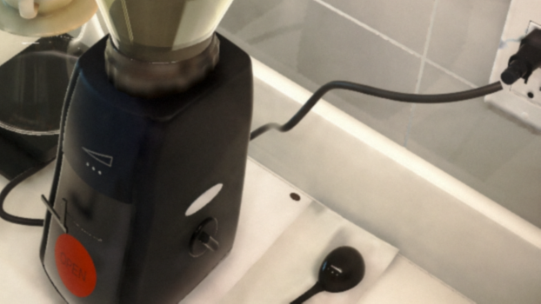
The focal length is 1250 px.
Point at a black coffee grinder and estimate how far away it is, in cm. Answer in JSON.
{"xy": [186, 110], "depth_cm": 90.8}
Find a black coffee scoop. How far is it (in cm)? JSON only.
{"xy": [346, 263], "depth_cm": 107.2}
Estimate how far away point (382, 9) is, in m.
1.001
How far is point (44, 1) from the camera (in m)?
1.078
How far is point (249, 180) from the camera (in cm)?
117.1
